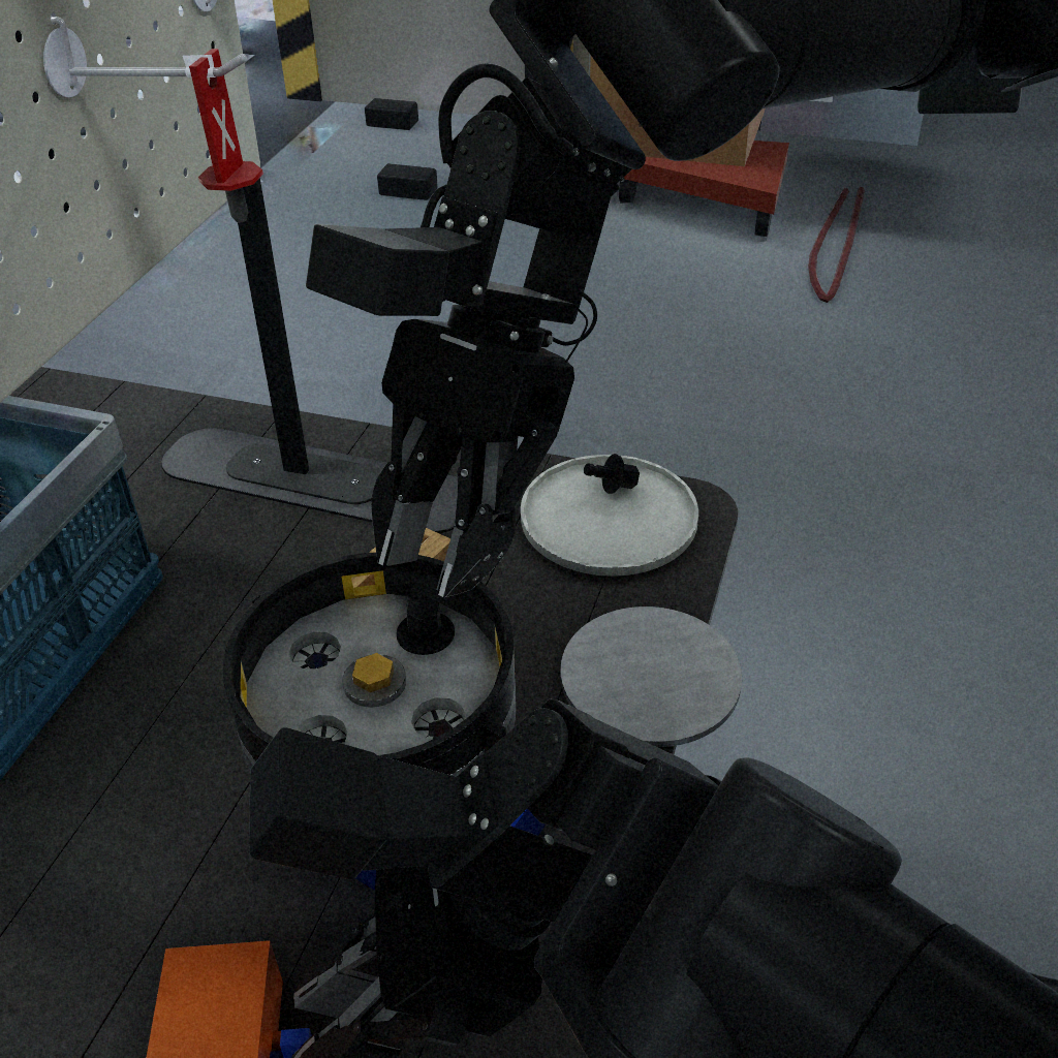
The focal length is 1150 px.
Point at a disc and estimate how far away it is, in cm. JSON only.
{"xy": [679, 689], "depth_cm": 77.4}
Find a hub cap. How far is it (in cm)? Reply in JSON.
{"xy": [588, 521], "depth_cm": 91.3}
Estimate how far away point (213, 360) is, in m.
2.383
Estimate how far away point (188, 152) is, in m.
0.708
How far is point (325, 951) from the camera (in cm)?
56.5
